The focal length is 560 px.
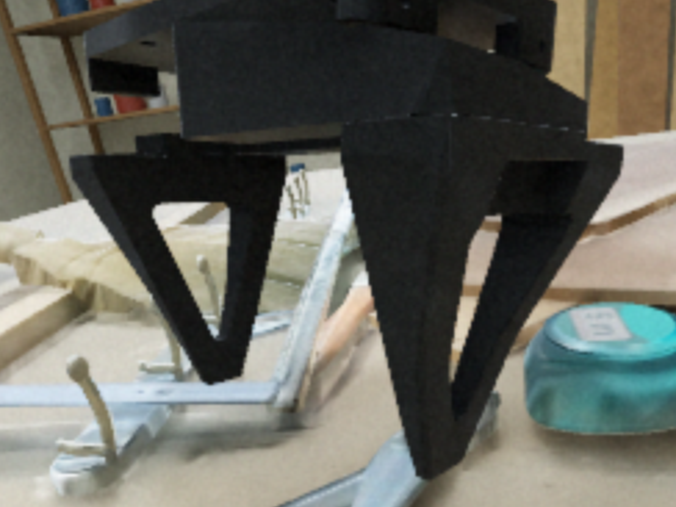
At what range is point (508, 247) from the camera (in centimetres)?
12.8

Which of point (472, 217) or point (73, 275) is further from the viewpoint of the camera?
point (73, 275)

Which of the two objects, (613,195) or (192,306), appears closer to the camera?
(192,306)

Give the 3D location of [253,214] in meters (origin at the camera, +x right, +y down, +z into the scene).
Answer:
(-0.028, -0.011, 0.198)

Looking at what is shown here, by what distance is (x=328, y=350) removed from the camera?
309 millimetres

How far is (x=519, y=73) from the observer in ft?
0.297

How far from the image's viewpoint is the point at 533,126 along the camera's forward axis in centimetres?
9.4

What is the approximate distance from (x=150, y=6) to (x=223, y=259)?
13.30 inches

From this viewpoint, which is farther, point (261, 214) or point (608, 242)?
point (608, 242)

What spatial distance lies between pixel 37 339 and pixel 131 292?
2.95 inches

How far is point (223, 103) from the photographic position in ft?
0.382

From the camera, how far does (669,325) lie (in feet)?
0.710

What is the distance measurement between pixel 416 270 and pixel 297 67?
0.040m

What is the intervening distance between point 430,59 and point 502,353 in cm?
7.1

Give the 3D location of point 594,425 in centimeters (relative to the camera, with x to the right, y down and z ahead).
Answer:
(9.8, 6.6, 20.4)

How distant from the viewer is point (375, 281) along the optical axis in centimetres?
10.0

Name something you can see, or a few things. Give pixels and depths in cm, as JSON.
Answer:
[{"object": "straw broom", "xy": [109, 272], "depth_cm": 47.0}]

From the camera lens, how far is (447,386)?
0.113 m
